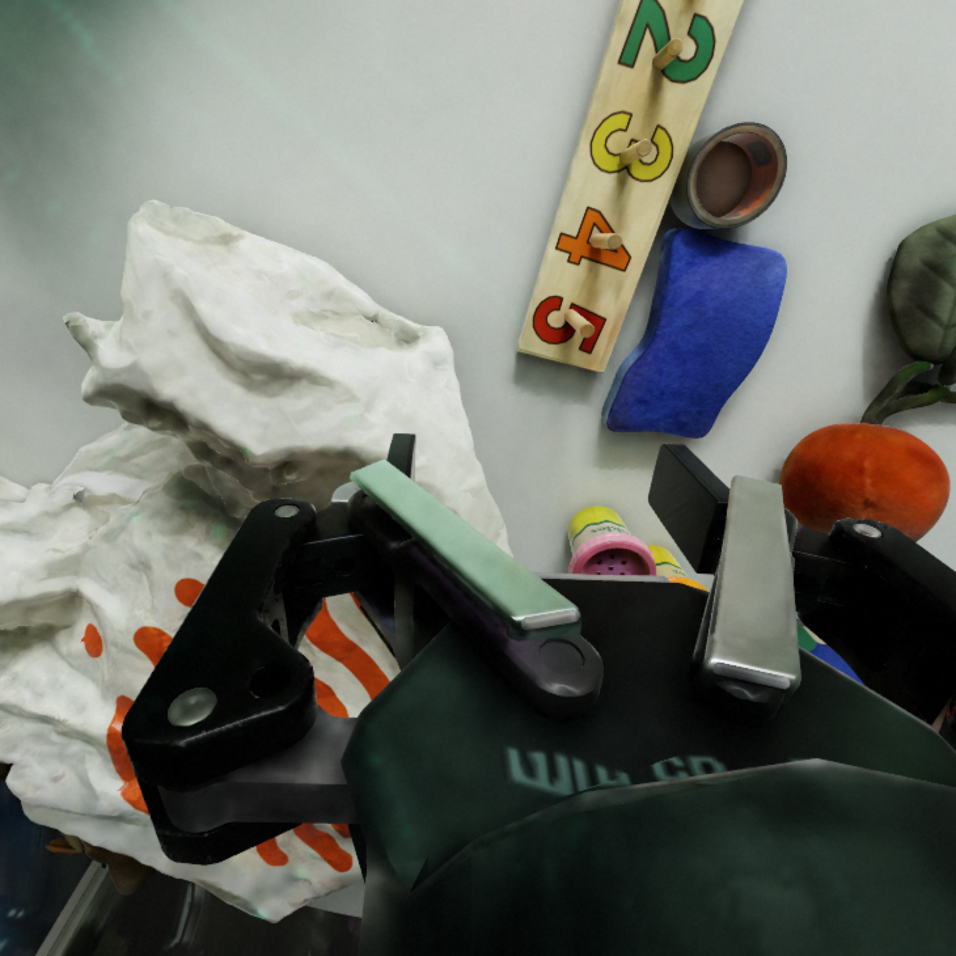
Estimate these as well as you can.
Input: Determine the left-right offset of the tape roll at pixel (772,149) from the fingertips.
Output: Estimate: 5 inches right.
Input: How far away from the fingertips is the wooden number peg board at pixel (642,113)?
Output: About 8 inches straight-line.
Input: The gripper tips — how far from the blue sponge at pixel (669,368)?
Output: Approximately 7 inches.
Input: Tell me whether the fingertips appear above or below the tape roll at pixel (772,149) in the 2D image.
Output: The fingertips appear below the tape roll at pixel (772,149) in the 2D image.
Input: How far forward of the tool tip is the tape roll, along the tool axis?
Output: Approx. 5 inches.
